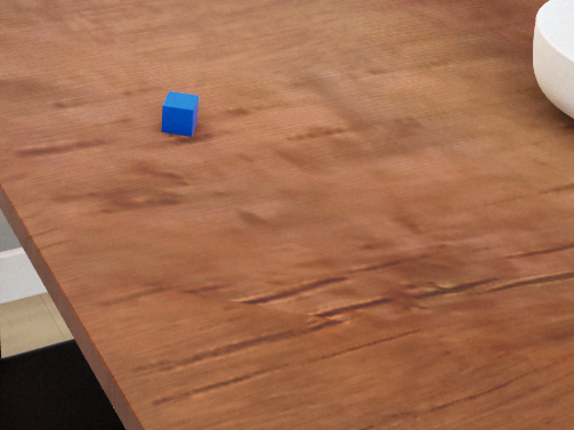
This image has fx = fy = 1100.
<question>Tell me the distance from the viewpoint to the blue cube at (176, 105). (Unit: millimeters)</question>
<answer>665 millimeters or so.</answer>
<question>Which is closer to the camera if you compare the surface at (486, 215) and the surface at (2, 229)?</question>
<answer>That would be the surface at (486, 215).</answer>
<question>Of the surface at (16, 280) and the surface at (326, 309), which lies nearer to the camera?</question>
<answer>The closer one is the surface at (326, 309).</answer>
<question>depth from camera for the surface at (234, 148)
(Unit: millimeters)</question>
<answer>668 millimeters.</answer>
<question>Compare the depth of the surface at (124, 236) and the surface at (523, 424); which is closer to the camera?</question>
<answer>The surface at (523, 424) is closest.</answer>
